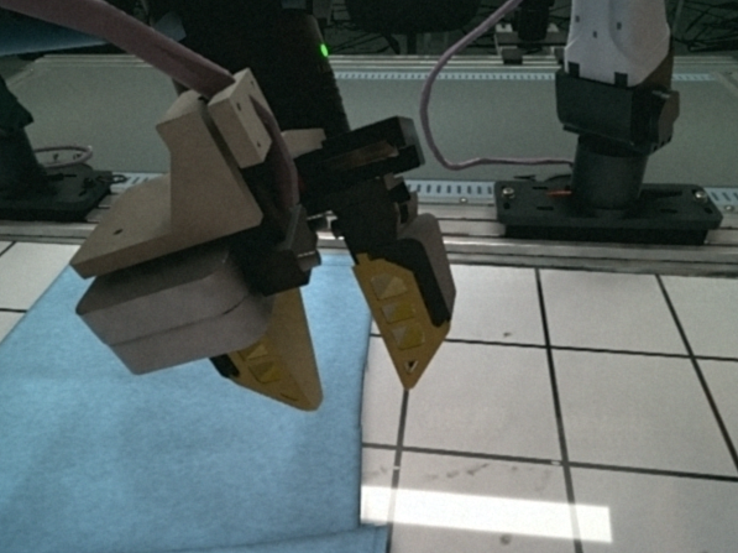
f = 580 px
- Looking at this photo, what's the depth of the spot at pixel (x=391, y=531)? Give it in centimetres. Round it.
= 32
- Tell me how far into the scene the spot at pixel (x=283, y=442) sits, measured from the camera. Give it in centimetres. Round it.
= 36
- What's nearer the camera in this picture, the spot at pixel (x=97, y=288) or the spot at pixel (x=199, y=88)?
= spot at pixel (x=199, y=88)
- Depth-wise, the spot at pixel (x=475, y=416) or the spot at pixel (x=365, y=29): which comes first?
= spot at pixel (x=475, y=416)
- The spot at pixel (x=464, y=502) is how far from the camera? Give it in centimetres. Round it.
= 33
